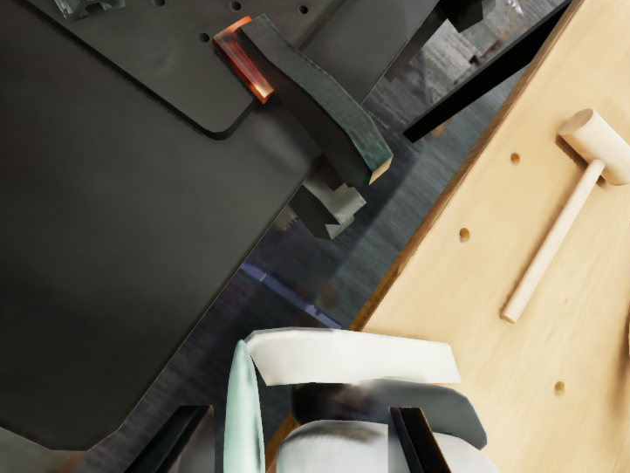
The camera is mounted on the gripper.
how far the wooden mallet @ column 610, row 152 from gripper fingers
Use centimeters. 32.2 centimeters.
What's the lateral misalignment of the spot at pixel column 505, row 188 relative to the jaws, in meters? 0.138 meters right.
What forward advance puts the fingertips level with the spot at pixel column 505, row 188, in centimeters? 21.2 centimeters.
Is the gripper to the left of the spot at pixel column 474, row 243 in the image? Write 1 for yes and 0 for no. 1
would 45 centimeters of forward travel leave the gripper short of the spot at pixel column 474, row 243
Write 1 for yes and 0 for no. 0
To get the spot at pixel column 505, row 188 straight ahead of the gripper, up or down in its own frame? Up.
